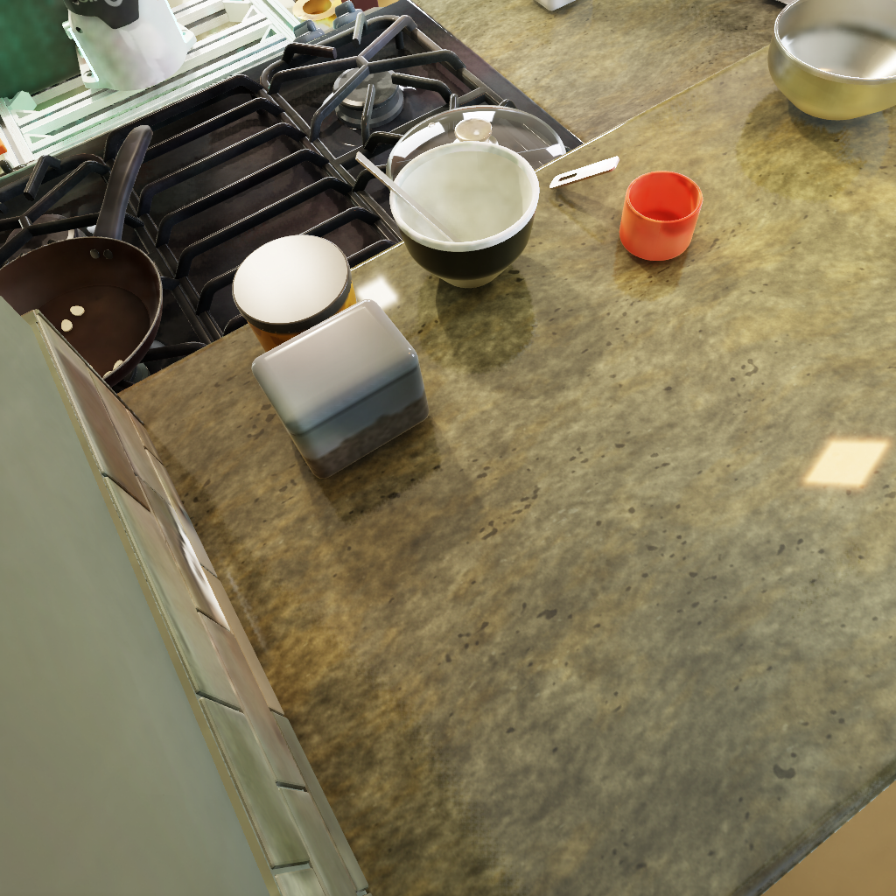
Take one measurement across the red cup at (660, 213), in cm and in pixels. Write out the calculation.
True size ≈ 6.6 cm
Opposite edges: (652, 260), (668, 171)
Apparent size = √((668 − 652)² + (260 − 171)²) = 90 px
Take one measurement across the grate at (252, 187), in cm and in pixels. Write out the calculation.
True size ≈ 21.3 cm
Opposite edges: (155, 247), (317, 149)
Apparent size = √((317 − 155)² + (247 − 149)²) = 189 px
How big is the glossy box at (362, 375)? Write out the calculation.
True size ≈ 8.9 cm
Opposite edges: (281, 424), (412, 346)
Apparent size = √((412 − 281)² + (424 − 346)²) = 152 px
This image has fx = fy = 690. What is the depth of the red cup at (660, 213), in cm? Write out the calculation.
Distance from the camera = focal length × true size ÷ apparent size = 690 × 6.6 ÷ 90 = 50.6 cm
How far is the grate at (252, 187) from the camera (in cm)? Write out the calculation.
Distance from the camera = focal length × true size ÷ apparent size = 690 × 21.3 ÷ 189 = 77.8 cm
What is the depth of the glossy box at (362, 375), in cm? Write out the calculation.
Distance from the camera = focal length × true size ÷ apparent size = 690 × 8.9 ÷ 152 = 40.4 cm
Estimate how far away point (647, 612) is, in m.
0.400
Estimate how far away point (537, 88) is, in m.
0.900
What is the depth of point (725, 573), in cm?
40.7
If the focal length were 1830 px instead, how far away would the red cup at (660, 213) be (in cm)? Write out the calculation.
Distance from the camera = focal length × true size ÷ apparent size = 1830 × 6.6 ÷ 90 = 134.2 cm
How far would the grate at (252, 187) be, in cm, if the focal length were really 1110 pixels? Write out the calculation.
Distance from the camera = focal length × true size ÷ apparent size = 1110 × 21.3 ÷ 189 = 125.1 cm
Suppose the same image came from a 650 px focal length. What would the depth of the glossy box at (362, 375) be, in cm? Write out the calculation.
Distance from the camera = focal length × true size ÷ apparent size = 650 × 8.9 ÷ 152 = 38.1 cm
